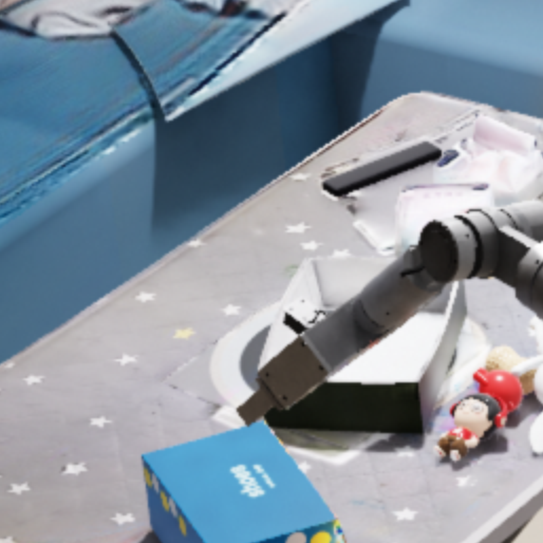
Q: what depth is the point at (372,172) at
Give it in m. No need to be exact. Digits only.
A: 4.6
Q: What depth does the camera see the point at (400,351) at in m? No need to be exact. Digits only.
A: 4.3
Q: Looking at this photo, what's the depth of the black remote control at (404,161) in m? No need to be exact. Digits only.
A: 4.6
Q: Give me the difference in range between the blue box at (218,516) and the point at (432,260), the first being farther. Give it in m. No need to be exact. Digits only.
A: 0.6
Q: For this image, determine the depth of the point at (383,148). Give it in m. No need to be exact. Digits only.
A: 4.7
